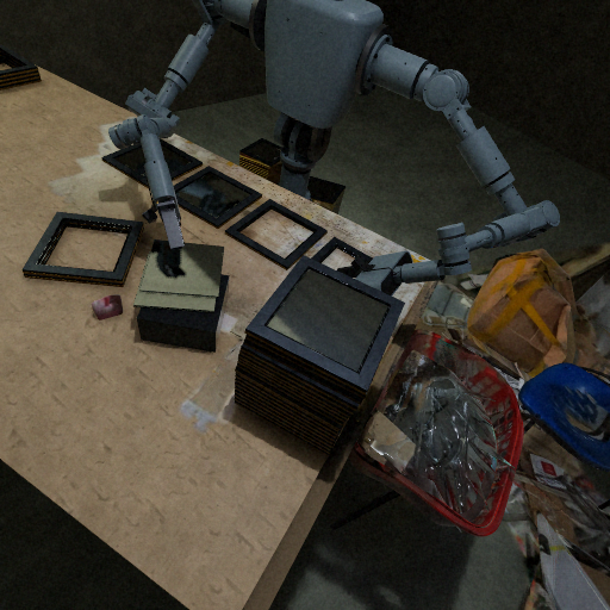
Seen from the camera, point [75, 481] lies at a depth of two feet.
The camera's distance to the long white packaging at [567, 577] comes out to five feet.
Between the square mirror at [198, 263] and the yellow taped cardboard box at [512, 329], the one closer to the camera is the square mirror.
